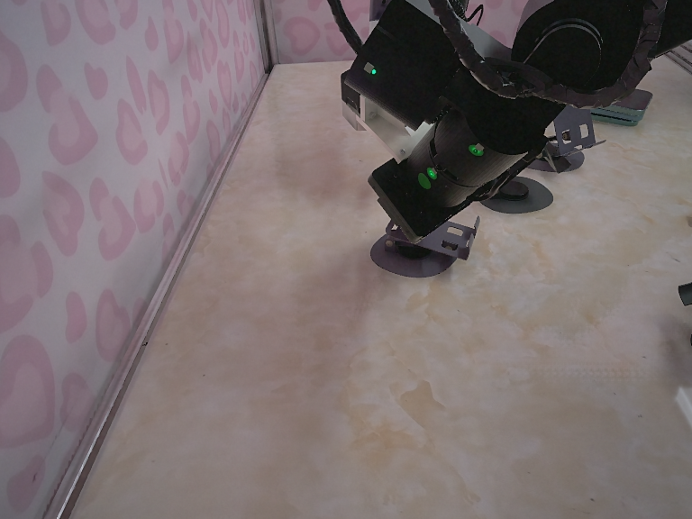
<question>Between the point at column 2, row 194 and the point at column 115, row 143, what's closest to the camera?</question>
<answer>The point at column 2, row 194 is in front.</answer>
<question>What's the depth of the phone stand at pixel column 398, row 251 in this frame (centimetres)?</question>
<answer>It's 56.2 centimeters away.</answer>
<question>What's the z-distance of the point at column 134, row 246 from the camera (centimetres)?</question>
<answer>I'd say 54.0 centimeters.</answer>
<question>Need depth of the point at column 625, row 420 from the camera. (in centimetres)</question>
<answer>Roughly 39.0 centimeters.</answer>
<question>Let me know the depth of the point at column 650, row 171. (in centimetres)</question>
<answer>Around 67.2 centimeters.</answer>
